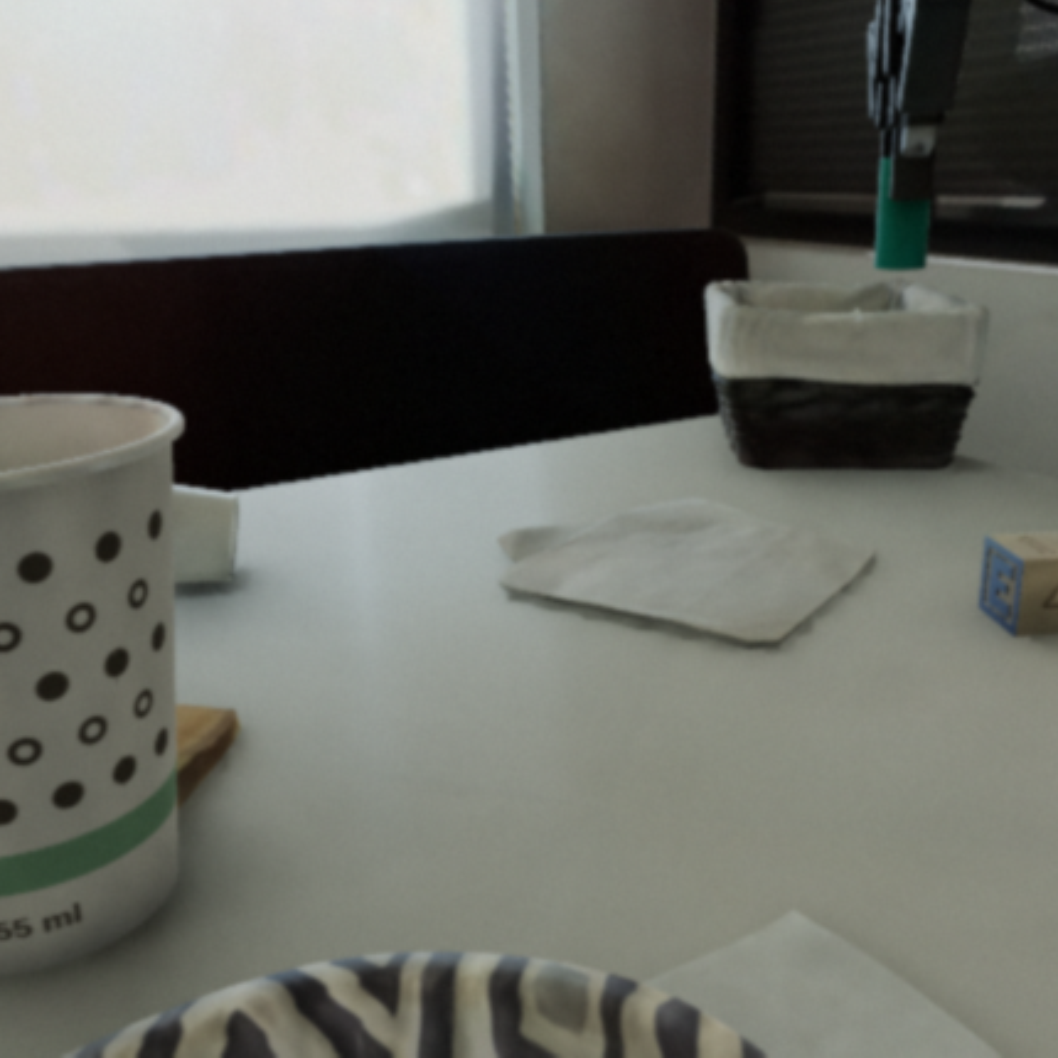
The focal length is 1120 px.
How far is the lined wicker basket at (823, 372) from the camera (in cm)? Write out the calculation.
Physical size ≈ 14.2 cm
Edges: (713, 373), (981, 373)
Size in the image = 981 − 713 = 268 px
Distance = focal length × physical size / size in the image = 1120 × 14.2 / 268 = 59.3 cm
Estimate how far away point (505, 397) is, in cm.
124.6
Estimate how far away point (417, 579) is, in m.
0.477
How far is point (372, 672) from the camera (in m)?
0.389
